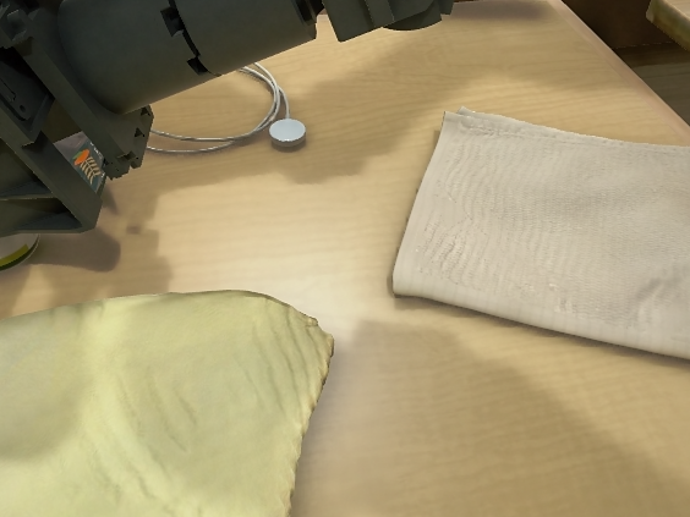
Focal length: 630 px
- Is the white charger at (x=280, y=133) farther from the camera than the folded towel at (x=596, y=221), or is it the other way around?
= white charger
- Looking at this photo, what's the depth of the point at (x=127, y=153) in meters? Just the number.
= 0.308
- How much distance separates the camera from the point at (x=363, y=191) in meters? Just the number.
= 0.440
